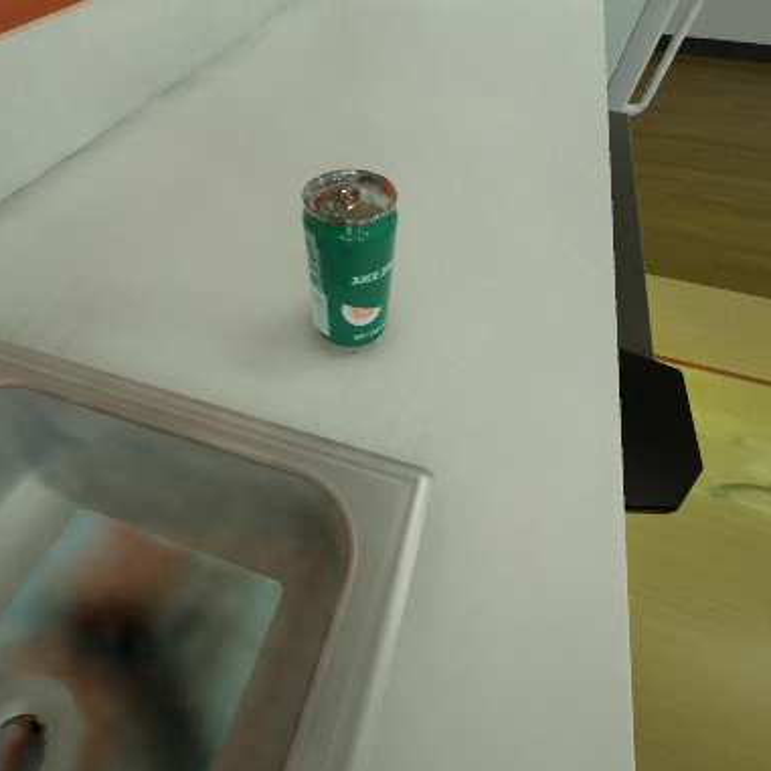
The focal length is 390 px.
Say the depth of the green can. (in millimeters) Number only.
214
Estimate the green can's real width, not how big it looks in the image. (in millimeters) Number only.
54
